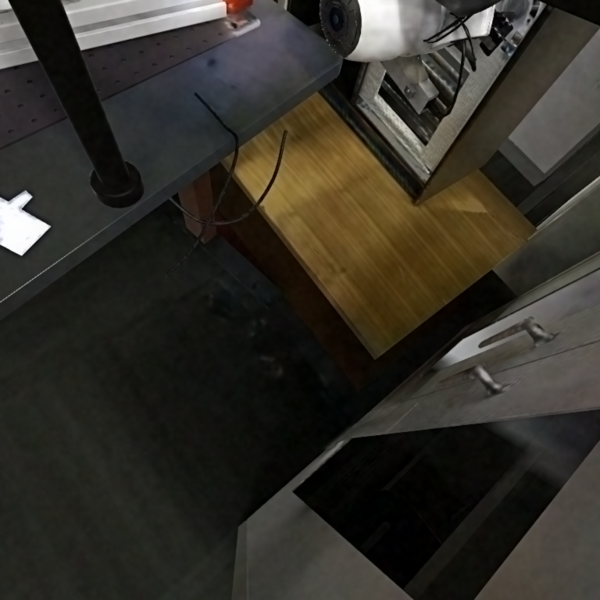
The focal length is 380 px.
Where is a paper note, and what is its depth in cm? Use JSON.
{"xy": [22, 231], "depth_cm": 36.7}
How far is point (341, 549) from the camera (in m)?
0.39
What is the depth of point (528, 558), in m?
0.20
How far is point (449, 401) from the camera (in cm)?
59.4
